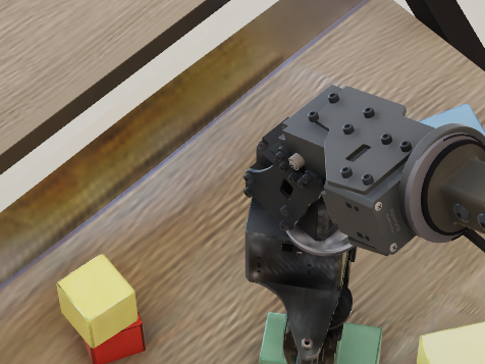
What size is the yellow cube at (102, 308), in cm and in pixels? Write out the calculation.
Real size ≈ 4.0 cm
Edges: (77, 269), (118, 332)
Size in the image = √((118 − 77)² + (332 − 269)²) = 75 px
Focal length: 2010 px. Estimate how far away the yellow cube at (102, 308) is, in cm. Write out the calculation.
Depth = focal length × real size ÷ size in the image = 2010 × 4.0 ÷ 75 = 107.2 cm
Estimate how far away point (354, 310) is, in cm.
108.1
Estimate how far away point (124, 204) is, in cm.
111.3
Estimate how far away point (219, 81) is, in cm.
115.3
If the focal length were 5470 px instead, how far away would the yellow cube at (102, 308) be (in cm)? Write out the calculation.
Depth = focal length × real size ÷ size in the image = 5470 × 4.0 ÷ 75 = 291.7 cm
